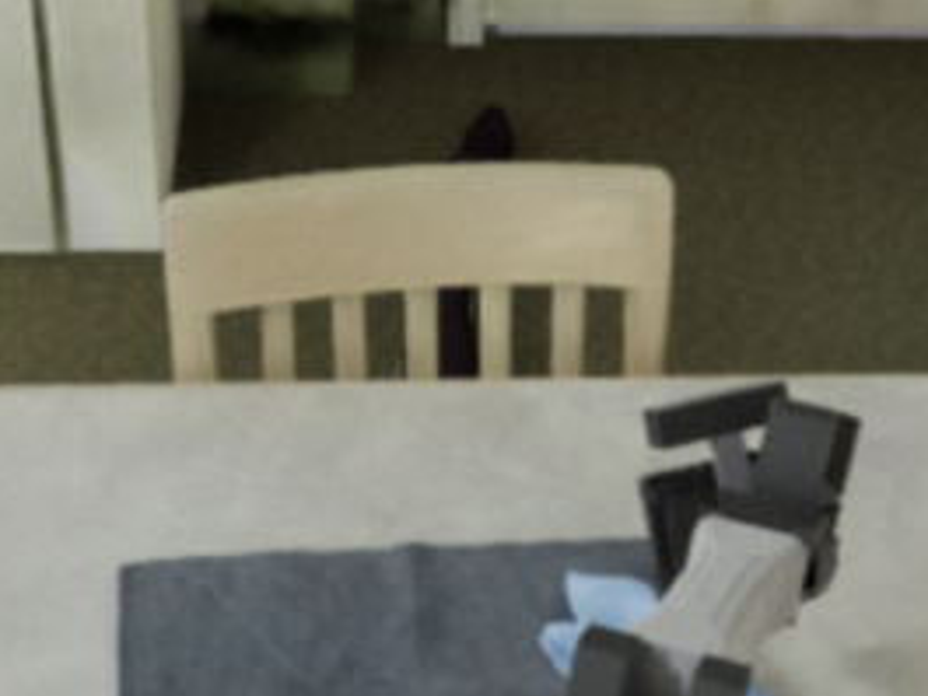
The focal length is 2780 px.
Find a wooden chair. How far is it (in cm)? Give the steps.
Pixel: (222, 250)
Edge pixels: (168, 276), (672, 269)
Apparent span = sqrt((672 - 168)**2 + (276 - 269)**2) = 504 px
Real span ~ 41.4 cm
Depth = focal length * real span / apparent span = 2780 * 41.4 / 504 = 228.4 cm
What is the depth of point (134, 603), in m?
2.04
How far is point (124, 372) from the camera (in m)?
3.45
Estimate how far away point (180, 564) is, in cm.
207.7
